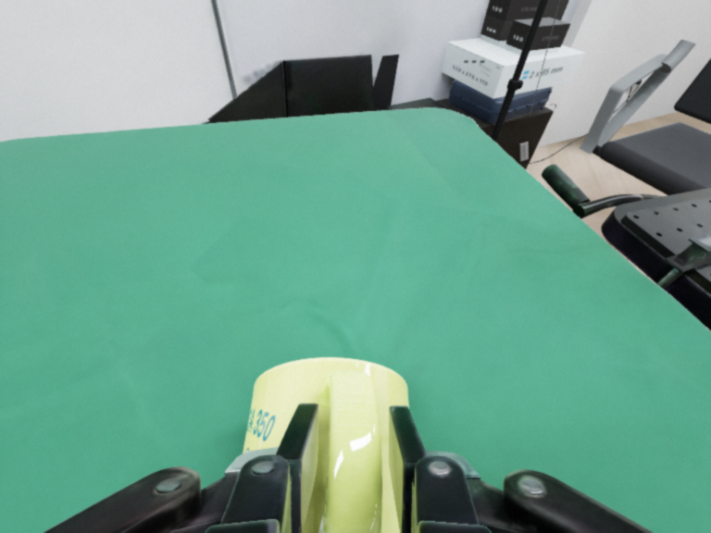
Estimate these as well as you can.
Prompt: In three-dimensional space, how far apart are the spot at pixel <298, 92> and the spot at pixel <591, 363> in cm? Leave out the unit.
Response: 122.2

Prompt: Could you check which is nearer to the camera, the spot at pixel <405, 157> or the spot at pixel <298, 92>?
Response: spot at pixel <405, 157>

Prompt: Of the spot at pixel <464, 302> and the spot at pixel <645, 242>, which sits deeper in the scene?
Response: spot at pixel <645, 242>

